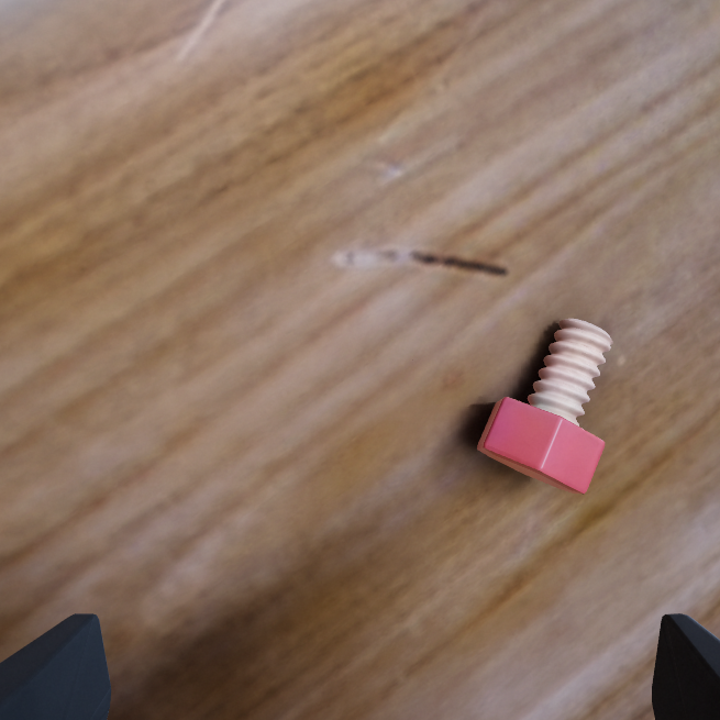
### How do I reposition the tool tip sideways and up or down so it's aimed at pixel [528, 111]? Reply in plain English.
Move 28 millimetres right and 53 millimetres up to align with pixel [528, 111].

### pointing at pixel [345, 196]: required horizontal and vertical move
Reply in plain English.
9 millimetres left and 39 millimetres up.

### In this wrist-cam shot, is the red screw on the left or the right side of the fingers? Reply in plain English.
I'm going with right.

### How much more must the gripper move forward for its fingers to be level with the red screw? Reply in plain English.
Approximately 59 millimetres.

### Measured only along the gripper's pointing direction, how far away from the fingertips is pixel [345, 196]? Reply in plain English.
Approximately 75 millimetres.

